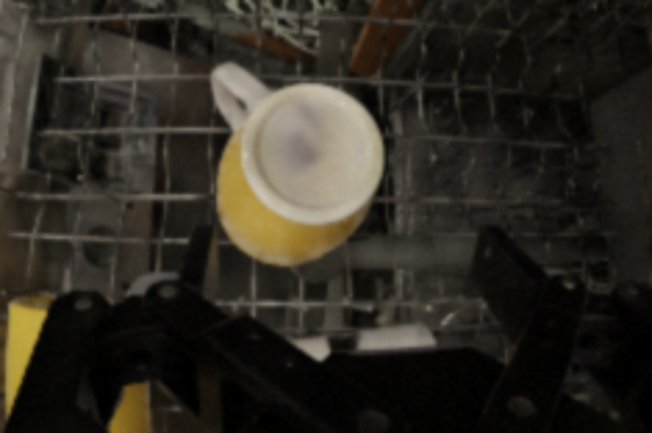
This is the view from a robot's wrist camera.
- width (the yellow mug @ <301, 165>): 8cm
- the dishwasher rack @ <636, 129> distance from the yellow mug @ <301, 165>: 29cm
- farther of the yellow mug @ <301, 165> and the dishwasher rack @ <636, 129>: The dishwasher rack
